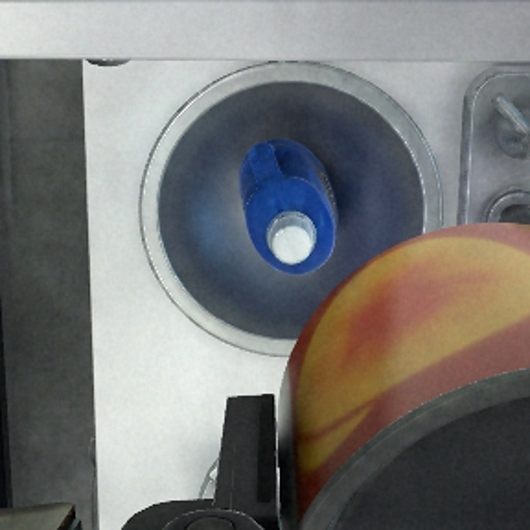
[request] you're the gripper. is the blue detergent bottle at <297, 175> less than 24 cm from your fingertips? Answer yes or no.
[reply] No.
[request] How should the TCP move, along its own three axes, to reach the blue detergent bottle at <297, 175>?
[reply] 2.5 cm left, then 6.0 cm down, then 42.6 cm forward.
